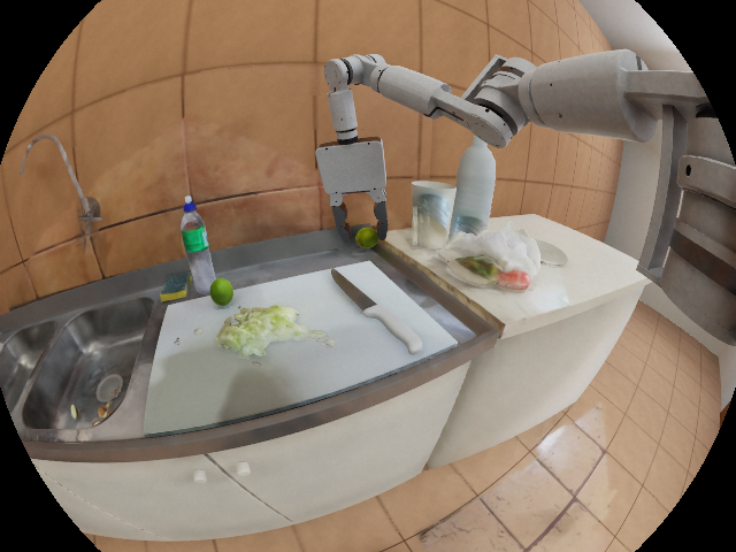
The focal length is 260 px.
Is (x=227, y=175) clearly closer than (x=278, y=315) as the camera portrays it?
No

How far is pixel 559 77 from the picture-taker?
6.47 inches

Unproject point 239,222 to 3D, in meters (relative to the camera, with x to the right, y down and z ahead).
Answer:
(-0.345, -0.144, 0.647)

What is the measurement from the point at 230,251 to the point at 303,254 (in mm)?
212

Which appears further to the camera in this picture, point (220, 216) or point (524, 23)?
point (524, 23)

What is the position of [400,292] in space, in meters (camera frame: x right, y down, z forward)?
(0.070, 0.036, 0.564)

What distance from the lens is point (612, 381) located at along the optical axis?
3.746 feet

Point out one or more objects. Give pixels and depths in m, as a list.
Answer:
- container (431, 205): 0.670 m
- steel sink basin (104, 334): 0.498 m
- kitchen knife (382, 314): 0.468 m
- green lime (224, 292): 0.483 m
- white cutting board (297, 372): 0.366 m
- plastic bag (503, 267): 0.552 m

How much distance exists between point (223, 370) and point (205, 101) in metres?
0.609

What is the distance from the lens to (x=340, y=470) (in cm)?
48.9

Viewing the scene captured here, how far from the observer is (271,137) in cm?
58.5

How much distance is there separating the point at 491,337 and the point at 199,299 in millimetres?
617

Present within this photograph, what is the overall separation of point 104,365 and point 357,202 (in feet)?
2.940

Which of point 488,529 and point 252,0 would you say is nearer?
point 252,0

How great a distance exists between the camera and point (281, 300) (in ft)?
1.743

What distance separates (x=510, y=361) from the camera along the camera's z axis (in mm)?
592

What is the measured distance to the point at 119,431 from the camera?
0.716 ft

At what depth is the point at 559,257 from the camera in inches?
28.06
